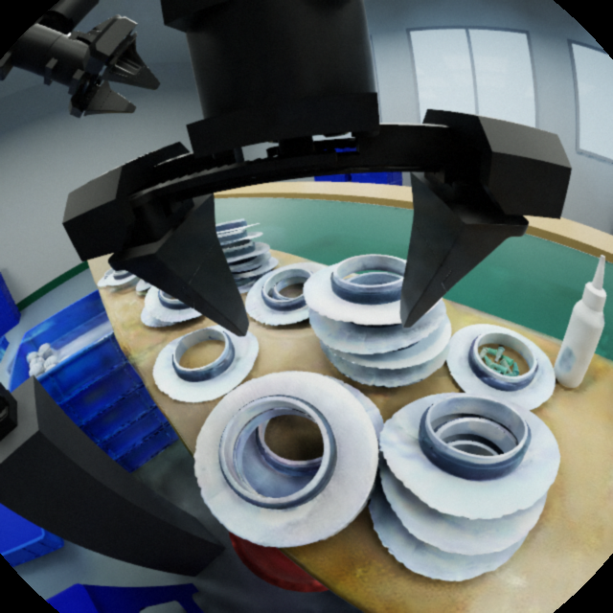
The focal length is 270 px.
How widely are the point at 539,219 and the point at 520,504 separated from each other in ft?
2.77

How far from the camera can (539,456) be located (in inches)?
3.60

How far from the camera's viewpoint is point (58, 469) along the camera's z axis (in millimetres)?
187

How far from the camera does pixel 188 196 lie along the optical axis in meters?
0.09

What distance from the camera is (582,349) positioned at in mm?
135

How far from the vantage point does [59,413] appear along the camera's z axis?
269mm

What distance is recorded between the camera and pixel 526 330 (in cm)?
22.3

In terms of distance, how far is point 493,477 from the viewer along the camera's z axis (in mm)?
88

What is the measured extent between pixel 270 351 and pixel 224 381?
0.05 m

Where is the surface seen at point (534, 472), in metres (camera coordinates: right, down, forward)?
(0.115, 0.083, 0.083)

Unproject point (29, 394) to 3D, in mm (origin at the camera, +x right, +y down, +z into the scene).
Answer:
(-374, 118, 213)

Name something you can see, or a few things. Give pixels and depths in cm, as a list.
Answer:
- white glue bottle [574, 371]: 14.4 cm
- white ring [239, 468]: 14.1 cm

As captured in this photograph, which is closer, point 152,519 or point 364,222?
point 152,519

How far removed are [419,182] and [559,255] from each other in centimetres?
62.3

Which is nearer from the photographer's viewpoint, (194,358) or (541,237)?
(194,358)

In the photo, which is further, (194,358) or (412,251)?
(194,358)

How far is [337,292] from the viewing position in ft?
0.65

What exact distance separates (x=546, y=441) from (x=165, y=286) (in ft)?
0.70
